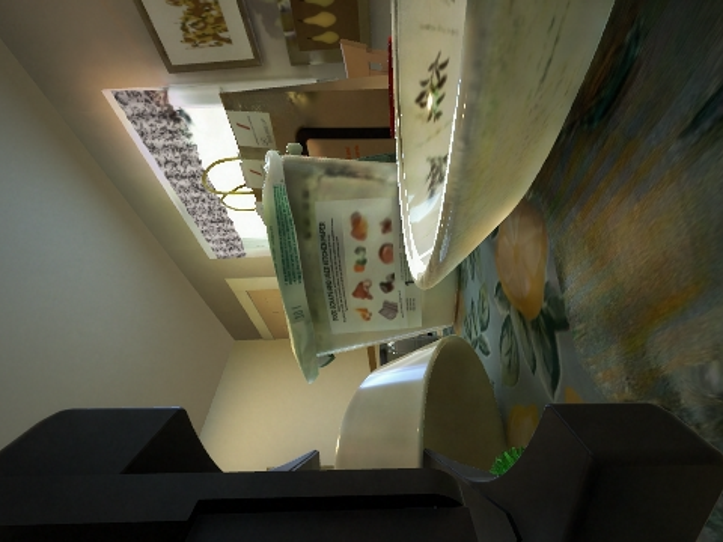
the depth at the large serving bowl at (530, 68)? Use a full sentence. The distance between the lens and the large serving bowl at (530, 68) is 0.061 meters.
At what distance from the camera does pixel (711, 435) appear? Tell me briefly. The distance between the lens and pixel (711, 435) is 0.072 meters.
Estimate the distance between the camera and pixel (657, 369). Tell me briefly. Pixel (657, 369) appears at a camera distance of 0.087 meters.
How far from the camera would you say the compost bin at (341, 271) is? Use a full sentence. The distance between the camera and the compost bin at (341, 271) comes out to 0.335 meters.
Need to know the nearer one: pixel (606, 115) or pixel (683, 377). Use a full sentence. Looking at pixel (606, 115) and pixel (683, 377), what sits nearer the lens is pixel (683, 377).
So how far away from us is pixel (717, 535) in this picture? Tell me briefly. Pixel (717, 535) appears at a camera distance of 0.071 meters.
